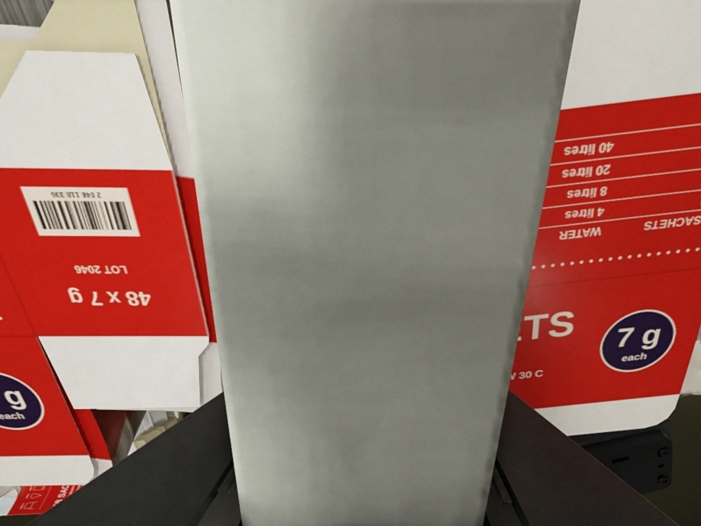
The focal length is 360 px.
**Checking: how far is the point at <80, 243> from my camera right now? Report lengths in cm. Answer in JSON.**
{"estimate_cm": 17.7}

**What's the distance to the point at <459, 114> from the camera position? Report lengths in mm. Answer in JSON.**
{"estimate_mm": 26}

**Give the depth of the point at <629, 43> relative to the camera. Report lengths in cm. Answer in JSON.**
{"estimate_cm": 13.7}

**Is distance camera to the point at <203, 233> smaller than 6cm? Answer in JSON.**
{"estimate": true}

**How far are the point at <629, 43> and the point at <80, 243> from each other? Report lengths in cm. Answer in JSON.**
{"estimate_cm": 25.3}

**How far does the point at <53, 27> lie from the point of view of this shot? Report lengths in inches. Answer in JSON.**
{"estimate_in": 5.7}

